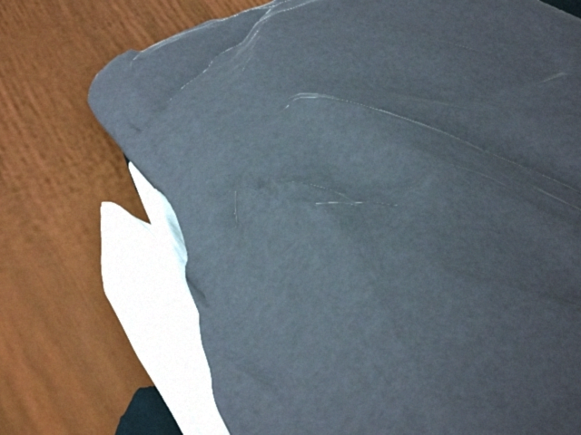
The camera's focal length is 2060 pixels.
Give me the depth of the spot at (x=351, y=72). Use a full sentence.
The range from the camera to the spot at (x=351, y=72) is 64.1 centimetres.
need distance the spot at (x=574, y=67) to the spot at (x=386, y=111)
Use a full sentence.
The actual distance between the spot at (x=574, y=67) and the spot at (x=386, y=111) is close to 8.1 centimetres.
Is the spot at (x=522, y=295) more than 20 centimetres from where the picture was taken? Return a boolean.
true
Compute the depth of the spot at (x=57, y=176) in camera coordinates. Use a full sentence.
From the viewpoint of this photo, the spot at (x=57, y=176) is 64.6 centimetres away.
